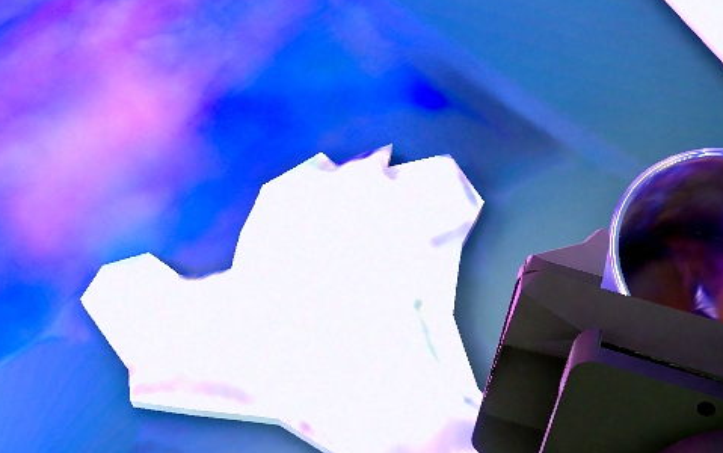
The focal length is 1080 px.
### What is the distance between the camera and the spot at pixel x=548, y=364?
281 millimetres.

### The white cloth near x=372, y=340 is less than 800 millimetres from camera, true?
Yes.

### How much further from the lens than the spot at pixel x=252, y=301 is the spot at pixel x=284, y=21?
71 millimetres.

